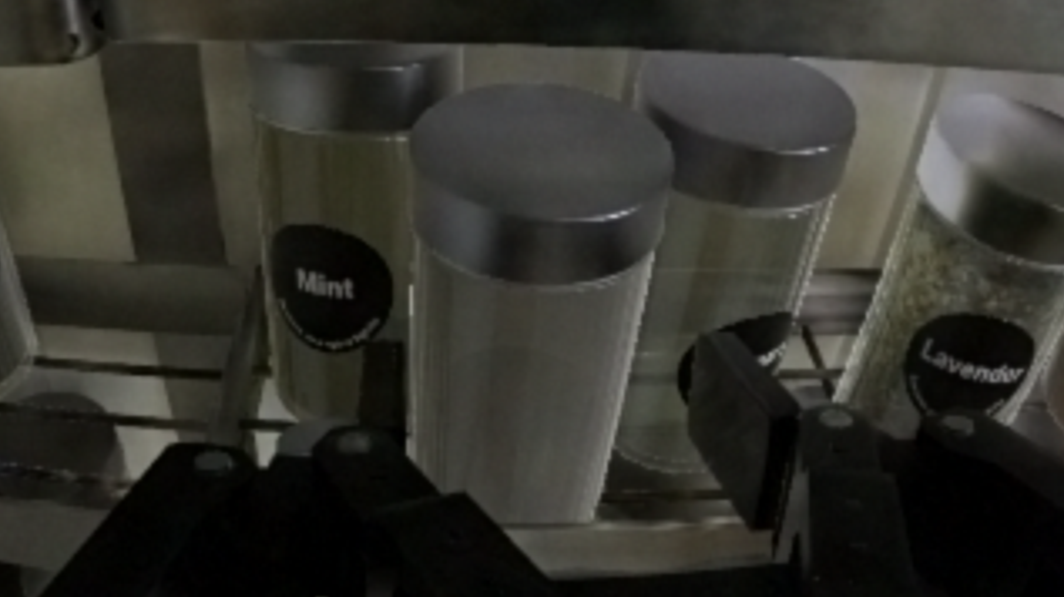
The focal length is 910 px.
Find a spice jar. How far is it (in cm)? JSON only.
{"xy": [562, 162], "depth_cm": 14.4}
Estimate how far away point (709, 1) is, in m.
0.111
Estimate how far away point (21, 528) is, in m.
0.172
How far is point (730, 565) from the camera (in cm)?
9.3
